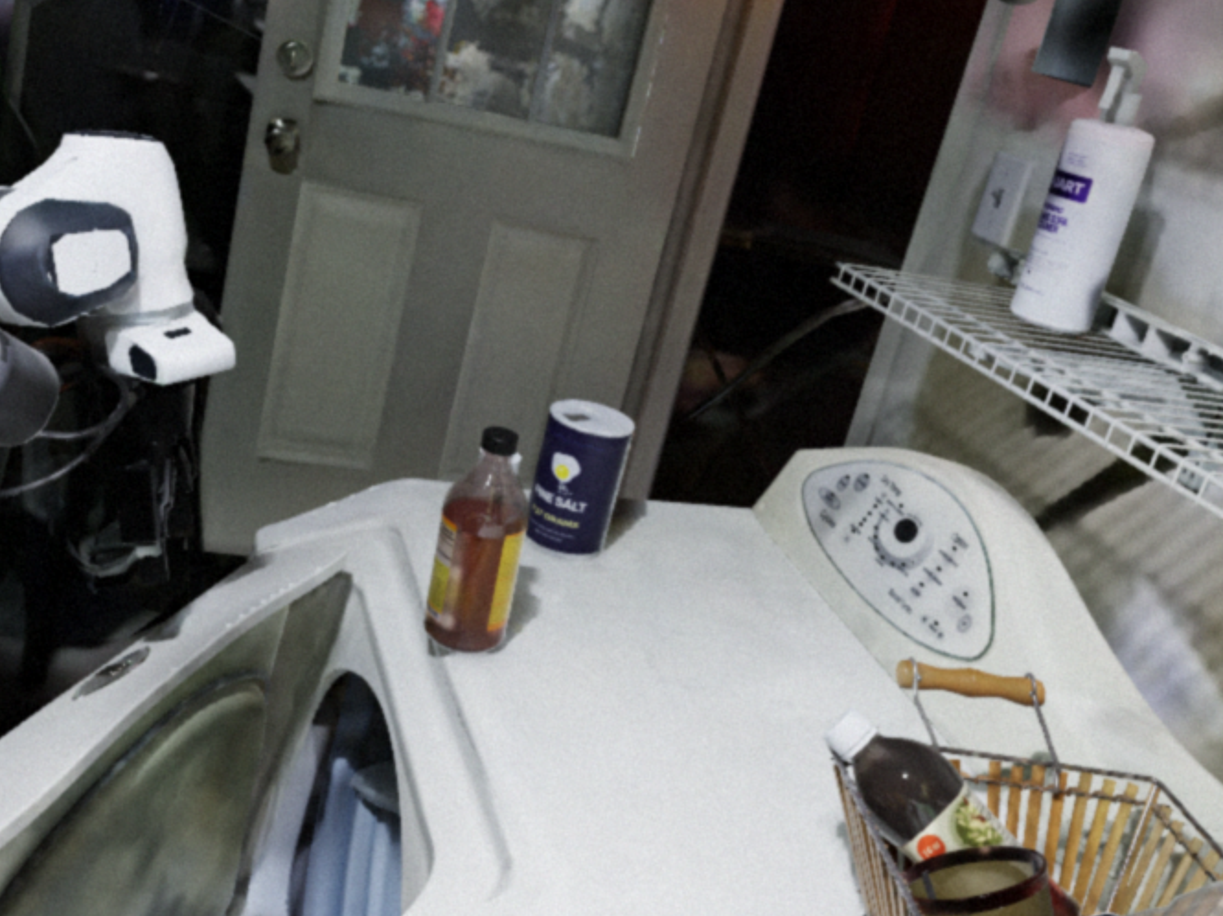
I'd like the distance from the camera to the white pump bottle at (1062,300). 1.309 m
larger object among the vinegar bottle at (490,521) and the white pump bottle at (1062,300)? the white pump bottle
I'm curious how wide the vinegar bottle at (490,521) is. 0.070 m
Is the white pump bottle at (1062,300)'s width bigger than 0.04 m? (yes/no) yes
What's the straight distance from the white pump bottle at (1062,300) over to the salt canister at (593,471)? 0.491 m
